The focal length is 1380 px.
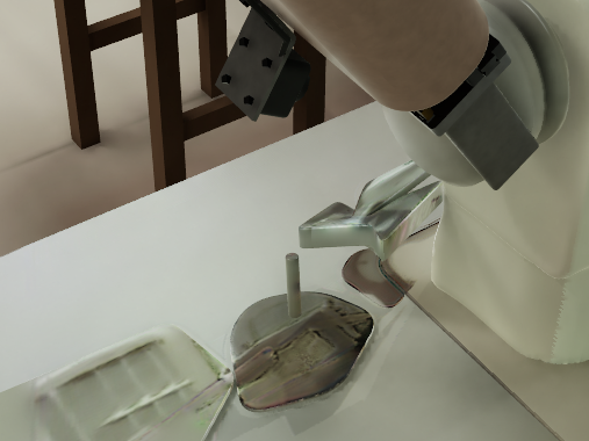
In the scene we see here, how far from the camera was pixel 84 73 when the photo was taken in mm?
1996

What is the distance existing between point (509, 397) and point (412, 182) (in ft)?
0.395

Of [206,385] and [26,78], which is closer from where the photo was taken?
[206,385]

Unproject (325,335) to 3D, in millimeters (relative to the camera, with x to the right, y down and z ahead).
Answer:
(17, 61, 728)

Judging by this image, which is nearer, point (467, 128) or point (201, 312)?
point (467, 128)

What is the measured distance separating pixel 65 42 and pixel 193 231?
1.222 m

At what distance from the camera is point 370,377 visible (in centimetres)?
70.9

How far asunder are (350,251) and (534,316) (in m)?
0.127

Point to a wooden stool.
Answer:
[170,139]

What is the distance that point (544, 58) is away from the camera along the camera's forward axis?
1.883 feet

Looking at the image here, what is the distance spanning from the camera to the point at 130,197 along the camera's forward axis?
1.992m

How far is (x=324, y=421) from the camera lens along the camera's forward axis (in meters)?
0.686

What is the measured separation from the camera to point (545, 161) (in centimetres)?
62.9

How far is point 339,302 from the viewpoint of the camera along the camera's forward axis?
748mm

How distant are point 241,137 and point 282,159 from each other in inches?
49.70

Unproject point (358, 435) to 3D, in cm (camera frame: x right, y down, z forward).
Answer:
(3.2, 10.6, 68.0)

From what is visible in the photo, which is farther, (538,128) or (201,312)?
(201,312)

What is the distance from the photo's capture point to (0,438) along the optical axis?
0.674 metres
